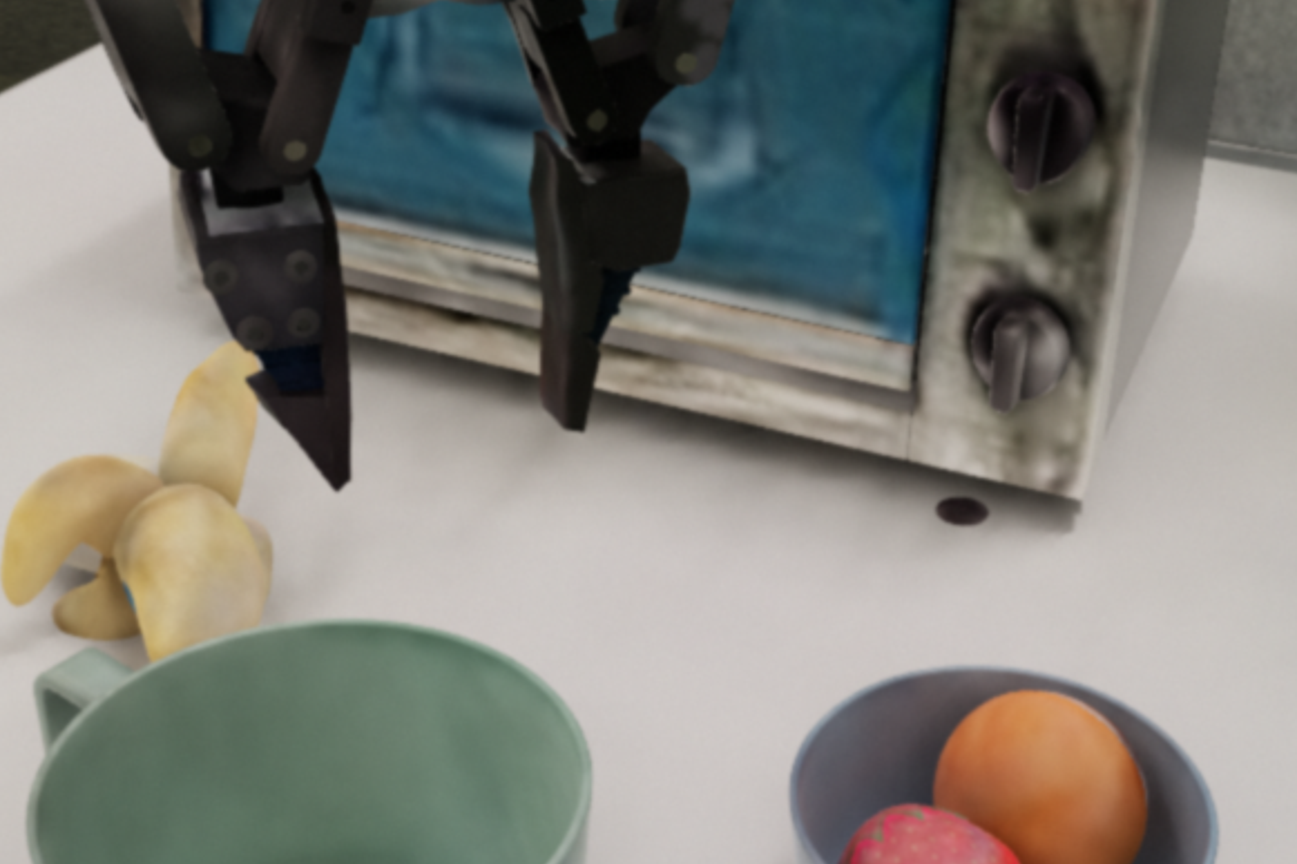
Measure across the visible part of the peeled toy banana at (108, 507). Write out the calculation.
True size ≈ 7.3 cm
Edge pixels: (11, 515), (238, 498)
Size in the image = √((238 − 11)² + (515 − 498)²) = 228 px
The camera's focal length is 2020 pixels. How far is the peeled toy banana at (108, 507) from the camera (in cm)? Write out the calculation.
Distance from the camera = focal length × true size ÷ size in the image = 2020 × 7.3 ÷ 228 = 64.7 cm
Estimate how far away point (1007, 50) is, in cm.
66.2
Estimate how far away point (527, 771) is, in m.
0.516
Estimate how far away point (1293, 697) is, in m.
0.654
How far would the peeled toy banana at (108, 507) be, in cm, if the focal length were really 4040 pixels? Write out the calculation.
Distance from the camera = focal length × true size ÷ size in the image = 4040 × 7.3 ÷ 228 = 129.4 cm
